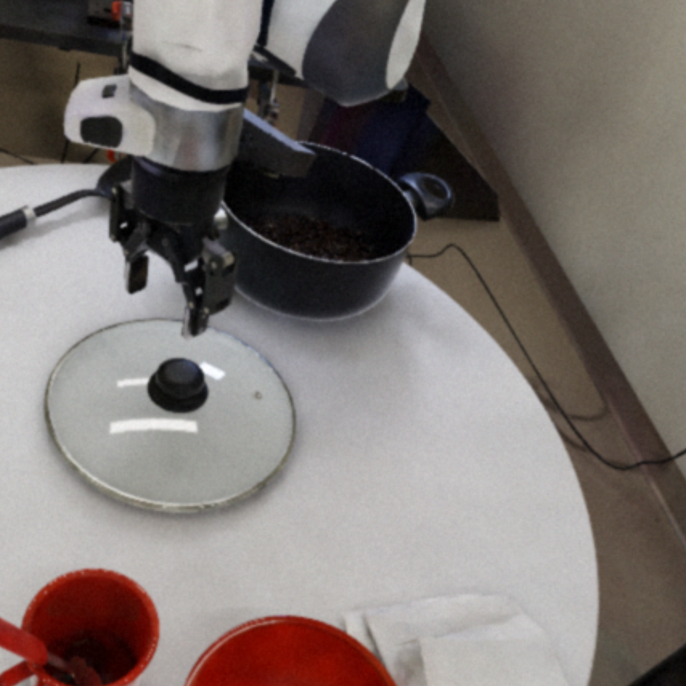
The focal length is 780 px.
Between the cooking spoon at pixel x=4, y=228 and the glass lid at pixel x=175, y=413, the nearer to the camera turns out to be the glass lid.
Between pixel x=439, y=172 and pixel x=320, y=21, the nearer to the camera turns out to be pixel x=320, y=21.
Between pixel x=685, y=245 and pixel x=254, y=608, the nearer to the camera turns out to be pixel x=254, y=608.
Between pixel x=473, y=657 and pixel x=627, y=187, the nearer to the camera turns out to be pixel x=473, y=657.
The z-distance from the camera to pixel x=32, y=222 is 34.9 inches.
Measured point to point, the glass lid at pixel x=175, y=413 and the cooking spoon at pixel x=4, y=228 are 12.7 inches apart.
